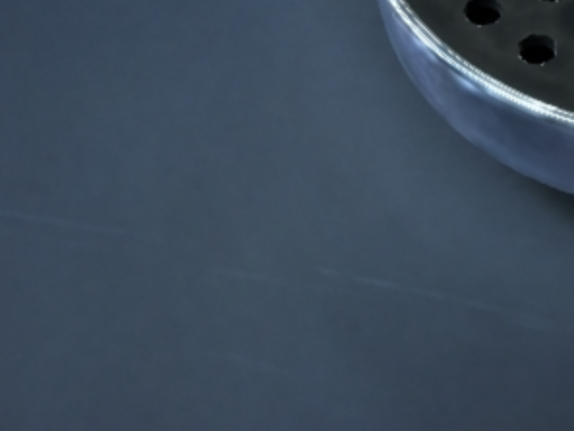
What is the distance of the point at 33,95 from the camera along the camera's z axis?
265 mm

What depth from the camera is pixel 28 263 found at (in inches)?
9.71

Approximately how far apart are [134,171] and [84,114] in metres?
0.014

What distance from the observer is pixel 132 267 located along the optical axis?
24.5cm

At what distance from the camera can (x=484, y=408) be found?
226 mm

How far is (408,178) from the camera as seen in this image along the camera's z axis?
0.249 metres

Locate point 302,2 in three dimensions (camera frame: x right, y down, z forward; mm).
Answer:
(2, -33, 271)

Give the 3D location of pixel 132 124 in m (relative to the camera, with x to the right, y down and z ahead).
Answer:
(-0.023, -0.013, 0.260)

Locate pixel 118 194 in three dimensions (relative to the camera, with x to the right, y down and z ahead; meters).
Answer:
(-0.024, -0.003, 0.252)

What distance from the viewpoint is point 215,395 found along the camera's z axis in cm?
23.1

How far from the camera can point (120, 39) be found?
27.0 cm

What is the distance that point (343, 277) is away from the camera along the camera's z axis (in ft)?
0.788

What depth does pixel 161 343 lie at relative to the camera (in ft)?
0.777
